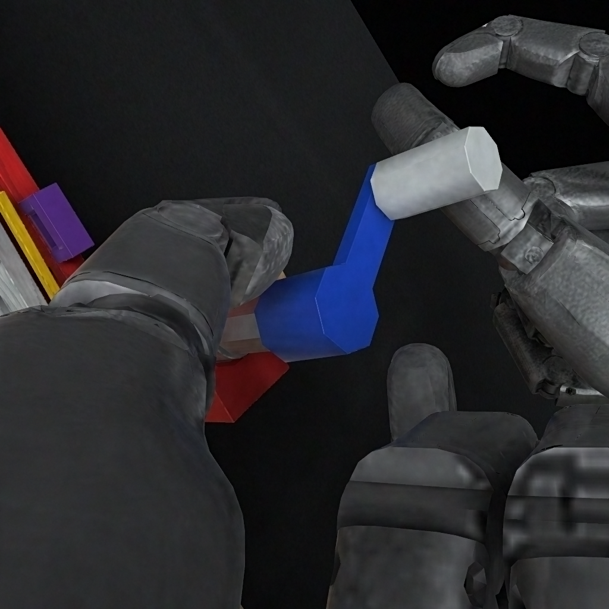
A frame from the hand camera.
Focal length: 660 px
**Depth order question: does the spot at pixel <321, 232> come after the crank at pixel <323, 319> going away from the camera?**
yes

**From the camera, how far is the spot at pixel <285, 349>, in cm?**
I'd say 14.8 centimeters.

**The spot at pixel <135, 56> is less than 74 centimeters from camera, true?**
yes

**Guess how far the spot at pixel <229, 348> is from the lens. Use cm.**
16.7 centimeters from the camera.

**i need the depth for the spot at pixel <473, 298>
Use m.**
The camera is 0.498 meters from the spot at pixel <473, 298>.

